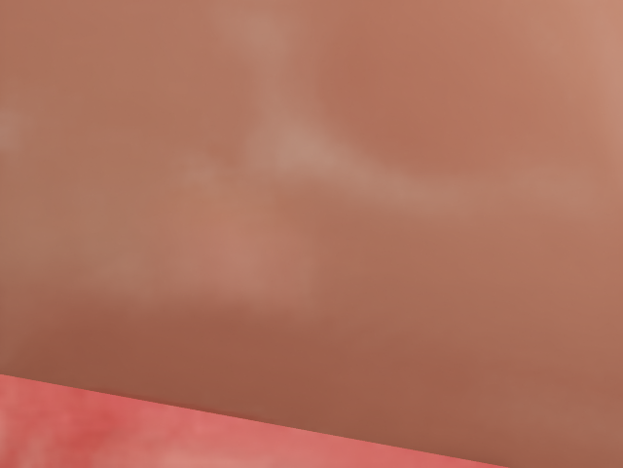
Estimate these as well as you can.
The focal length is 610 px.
The spot at pixel (147, 291) has a depth from the camera of 0.029 m.
The image puts the spot at pixel (388, 312) at a depth of 0.027 m.
Along the camera's viewing axis, the spot at pixel (468, 251) is 0.025 m out.
The z-distance from the camera to the spot at pixel (477, 212) is 0.024 m.
Measured in 3D, the distance from the spot at pixel (601, 295) to the spot at pixel (445, 117) is 0.010 m.
